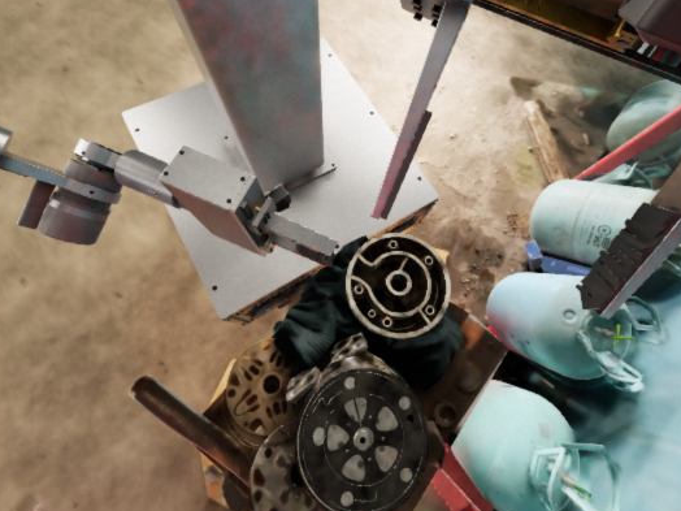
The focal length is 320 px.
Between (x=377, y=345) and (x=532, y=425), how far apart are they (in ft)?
1.619

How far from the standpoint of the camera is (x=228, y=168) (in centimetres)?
32.7

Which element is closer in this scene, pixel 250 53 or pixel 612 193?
pixel 250 53

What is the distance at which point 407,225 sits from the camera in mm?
819

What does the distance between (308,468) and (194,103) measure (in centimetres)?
76.3

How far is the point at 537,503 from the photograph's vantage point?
0.624 meters

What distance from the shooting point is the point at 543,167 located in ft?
3.855

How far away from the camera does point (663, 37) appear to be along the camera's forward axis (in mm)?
67

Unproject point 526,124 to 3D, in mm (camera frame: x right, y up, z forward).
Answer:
(757, 534, 1226)

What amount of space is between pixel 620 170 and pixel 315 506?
123.6cm

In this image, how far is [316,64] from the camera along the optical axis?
437 millimetres

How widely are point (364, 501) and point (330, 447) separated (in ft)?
0.159

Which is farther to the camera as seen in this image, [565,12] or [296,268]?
[296,268]

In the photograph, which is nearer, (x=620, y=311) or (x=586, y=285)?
(x=586, y=285)

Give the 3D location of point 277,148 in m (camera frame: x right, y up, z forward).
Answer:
(-0.108, 0.188, 0.562)

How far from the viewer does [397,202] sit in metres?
0.689

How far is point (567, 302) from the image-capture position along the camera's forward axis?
720 millimetres
